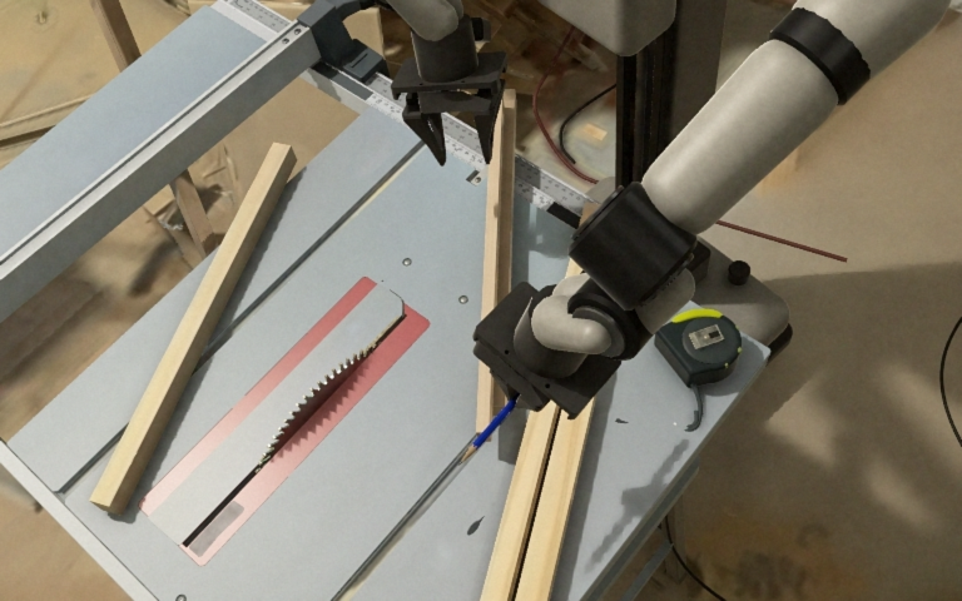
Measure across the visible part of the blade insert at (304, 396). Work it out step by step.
True span ~ 33.4 cm
Opposite edges: (168, 536), (402, 298)
Apparent span = sqrt((402 - 168)**2 + (536 - 298)**2) = 334 px
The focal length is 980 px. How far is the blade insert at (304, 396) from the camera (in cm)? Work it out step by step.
Distance = focal length * true span / apparent span = 980 * 33.4 / 334 = 98.0 cm
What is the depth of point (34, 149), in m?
1.234
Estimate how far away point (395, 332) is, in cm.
104.2
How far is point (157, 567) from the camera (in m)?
0.940
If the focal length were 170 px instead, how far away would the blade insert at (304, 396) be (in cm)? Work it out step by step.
Distance = focal length * true span / apparent span = 170 * 33.4 / 334 = 17.0 cm
